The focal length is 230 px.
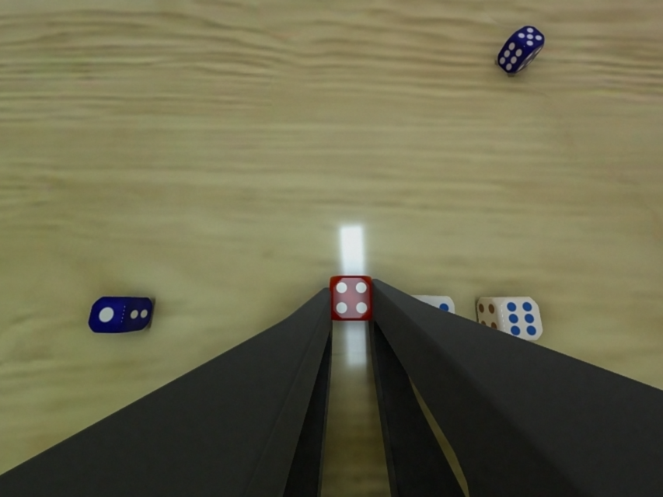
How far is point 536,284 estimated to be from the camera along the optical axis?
88mm

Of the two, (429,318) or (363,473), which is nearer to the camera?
(429,318)

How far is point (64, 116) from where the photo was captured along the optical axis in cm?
11.8

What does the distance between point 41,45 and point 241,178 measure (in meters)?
0.13

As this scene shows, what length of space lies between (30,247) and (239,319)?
9.5 centimetres

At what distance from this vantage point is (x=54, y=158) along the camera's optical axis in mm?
113

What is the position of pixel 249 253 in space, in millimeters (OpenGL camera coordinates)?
(-33, -2, -98)

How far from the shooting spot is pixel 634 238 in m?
0.09

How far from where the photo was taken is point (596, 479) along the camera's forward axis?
0.01m

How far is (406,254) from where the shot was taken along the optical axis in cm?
9.4

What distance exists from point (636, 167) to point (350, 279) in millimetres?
137

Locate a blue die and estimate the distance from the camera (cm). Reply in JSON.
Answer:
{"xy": [114, 307], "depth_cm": 8.4}

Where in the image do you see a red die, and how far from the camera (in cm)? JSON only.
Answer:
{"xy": [347, 296], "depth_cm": 7.2}

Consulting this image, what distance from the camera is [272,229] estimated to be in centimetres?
10.0

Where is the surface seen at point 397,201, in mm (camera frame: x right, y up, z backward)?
(29, 20, -99)

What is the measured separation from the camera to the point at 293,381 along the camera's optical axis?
0.03 m

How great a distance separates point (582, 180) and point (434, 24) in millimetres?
105

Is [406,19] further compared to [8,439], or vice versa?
[406,19]

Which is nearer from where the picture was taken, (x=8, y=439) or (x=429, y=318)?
(x=429, y=318)
